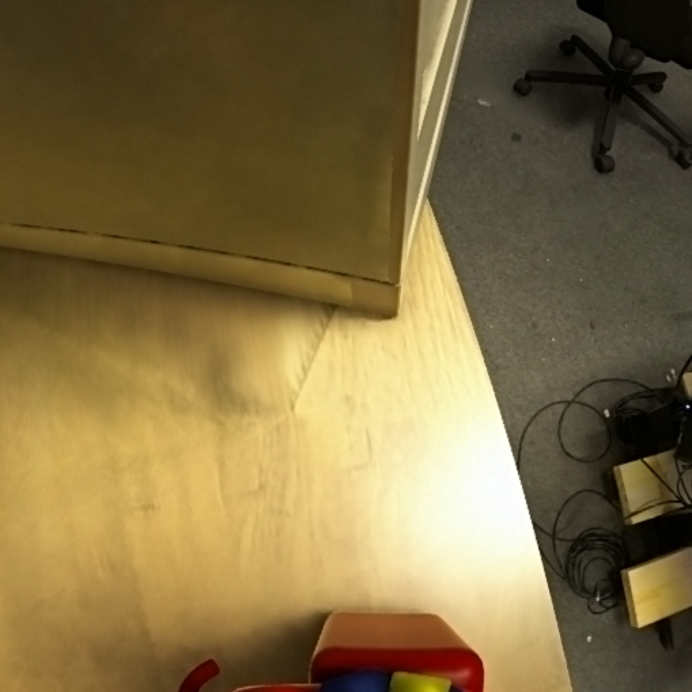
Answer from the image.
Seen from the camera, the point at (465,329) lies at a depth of 27.8 cm.
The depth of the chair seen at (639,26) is 96.4 cm.
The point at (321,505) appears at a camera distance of 24.9 cm.
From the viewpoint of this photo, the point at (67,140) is 18.7 cm away.
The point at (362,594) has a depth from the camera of 23.2 cm.
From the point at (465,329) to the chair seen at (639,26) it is 125.7 cm.
